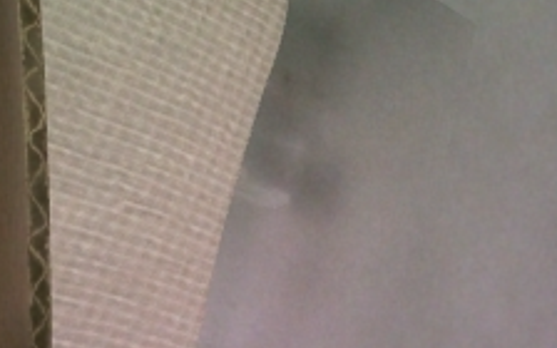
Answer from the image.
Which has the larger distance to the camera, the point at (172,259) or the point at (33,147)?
In terms of distance to the camera, between the point at (172,259) and the point at (33,147) the larger belongs to the point at (172,259).

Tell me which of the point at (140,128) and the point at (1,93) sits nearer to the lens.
When the point at (140,128) and the point at (1,93) are compared by distance to the camera, the closer is the point at (1,93).

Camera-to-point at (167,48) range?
The camera is separated from the point at (167,48) by 507 millimetres.

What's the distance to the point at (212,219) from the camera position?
The depth of the point at (212,219) is 538 millimetres.

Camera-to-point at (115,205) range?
From the lens, the point at (115,205) is about 493 millimetres away.

